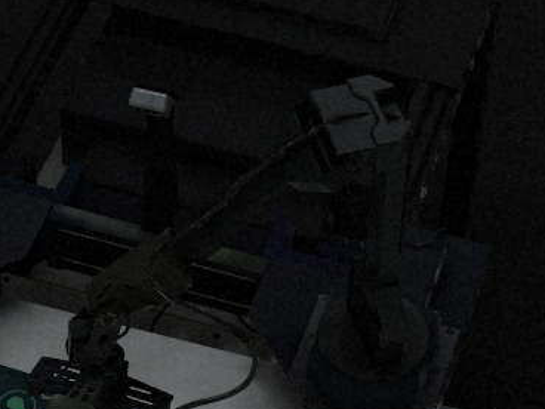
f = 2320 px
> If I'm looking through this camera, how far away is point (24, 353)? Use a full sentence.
The estimated depth of point (24, 353) from the camera is 273 centimeters.
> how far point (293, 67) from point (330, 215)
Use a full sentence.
Measured in 3D, the distance from point (293, 67) to point (330, 215) is 22 centimeters.
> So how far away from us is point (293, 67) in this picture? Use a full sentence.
Seen from the camera, point (293, 67) lies at a depth of 301 centimeters.
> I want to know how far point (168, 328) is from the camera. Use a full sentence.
The estimated depth of point (168, 328) from the camera is 288 centimeters.
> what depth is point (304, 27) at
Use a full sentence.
The estimated depth of point (304, 27) from the camera is 297 centimeters.
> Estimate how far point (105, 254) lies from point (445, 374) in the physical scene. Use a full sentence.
The estimated distance from point (105, 254) to point (445, 374) is 47 centimeters.
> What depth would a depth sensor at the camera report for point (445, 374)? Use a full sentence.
In camera coordinates, point (445, 374) has a depth of 260 centimeters.
